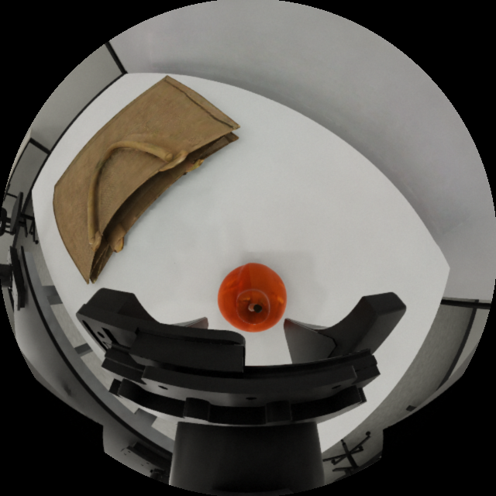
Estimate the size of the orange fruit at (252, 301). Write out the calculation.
Actual size ~ 7.7 cm
Opposite edges: (252, 262), (252, 332)
Size in pixels = 332 - 262 = 70 px
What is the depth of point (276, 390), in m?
0.025
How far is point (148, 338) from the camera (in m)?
0.036
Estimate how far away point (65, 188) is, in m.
0.202
